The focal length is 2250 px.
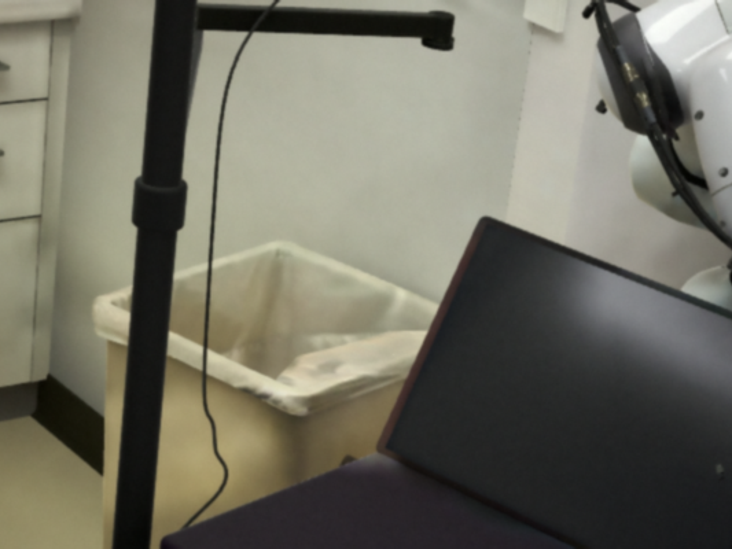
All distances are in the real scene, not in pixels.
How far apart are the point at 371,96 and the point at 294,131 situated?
209 mm

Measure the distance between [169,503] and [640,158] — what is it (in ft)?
3.662

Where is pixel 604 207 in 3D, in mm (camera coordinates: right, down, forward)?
(317, -88, 2975)

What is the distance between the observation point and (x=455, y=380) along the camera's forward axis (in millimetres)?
1998

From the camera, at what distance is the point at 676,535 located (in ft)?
6.043

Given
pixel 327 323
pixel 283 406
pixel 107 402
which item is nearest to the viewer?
pixel 283 406

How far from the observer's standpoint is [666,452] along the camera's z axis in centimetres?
186.8

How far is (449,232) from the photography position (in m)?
3.145

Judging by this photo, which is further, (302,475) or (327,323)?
(327,323)

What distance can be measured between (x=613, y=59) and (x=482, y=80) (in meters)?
1.248

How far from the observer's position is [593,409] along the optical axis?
1.916 meters

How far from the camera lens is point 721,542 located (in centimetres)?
181.9

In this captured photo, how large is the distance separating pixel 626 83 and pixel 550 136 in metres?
1.164

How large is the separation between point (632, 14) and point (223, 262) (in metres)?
1.454

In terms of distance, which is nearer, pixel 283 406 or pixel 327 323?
pixel 283 406

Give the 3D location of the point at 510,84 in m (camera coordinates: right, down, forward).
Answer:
(0.192, -0.254, 2.996)

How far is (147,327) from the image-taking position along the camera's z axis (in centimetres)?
196.8

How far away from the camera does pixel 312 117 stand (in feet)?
11.073

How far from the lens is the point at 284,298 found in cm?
331.4

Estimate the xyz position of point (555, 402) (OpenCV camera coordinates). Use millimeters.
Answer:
(163, 111, 1937)

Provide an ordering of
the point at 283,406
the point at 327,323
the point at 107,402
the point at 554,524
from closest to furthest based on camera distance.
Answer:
the point at 554,524, the point at 283,406, the point at 107,402, the point at 327,323

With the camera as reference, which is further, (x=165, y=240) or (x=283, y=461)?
(x=283, y=461)

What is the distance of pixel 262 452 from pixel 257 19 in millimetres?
693
